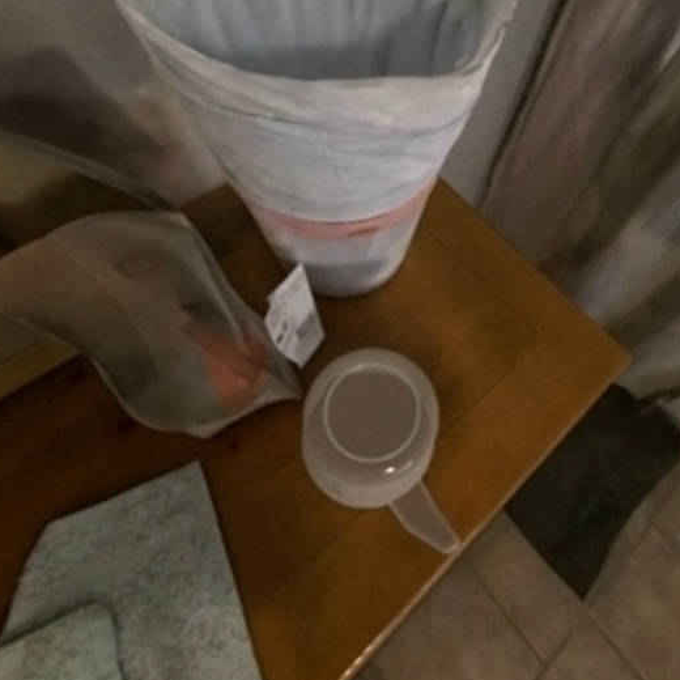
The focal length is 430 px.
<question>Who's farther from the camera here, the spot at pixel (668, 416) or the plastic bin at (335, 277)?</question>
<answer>spot at pixel (668, 416)</answer>
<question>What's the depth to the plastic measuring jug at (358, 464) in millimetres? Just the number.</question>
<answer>335</answer>
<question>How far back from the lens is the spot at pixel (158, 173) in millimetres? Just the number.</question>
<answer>521</answer>
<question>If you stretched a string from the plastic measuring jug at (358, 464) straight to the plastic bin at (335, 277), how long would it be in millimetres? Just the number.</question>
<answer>194</answer>
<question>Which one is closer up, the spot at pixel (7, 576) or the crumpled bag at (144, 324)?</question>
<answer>crumpled bag at (144, 324)</answer>
